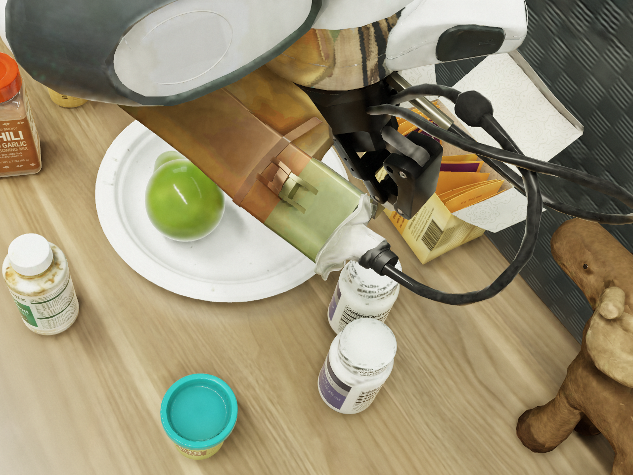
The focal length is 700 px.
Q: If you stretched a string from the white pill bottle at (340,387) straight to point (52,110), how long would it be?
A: 14.8 in
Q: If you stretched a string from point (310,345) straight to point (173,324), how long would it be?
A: 4.3 in
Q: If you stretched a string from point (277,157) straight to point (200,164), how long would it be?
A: 1.5 in
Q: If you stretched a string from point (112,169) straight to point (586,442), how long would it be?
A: 17.6 in
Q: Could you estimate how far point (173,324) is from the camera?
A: 21.8 in
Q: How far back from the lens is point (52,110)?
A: 25.6 in
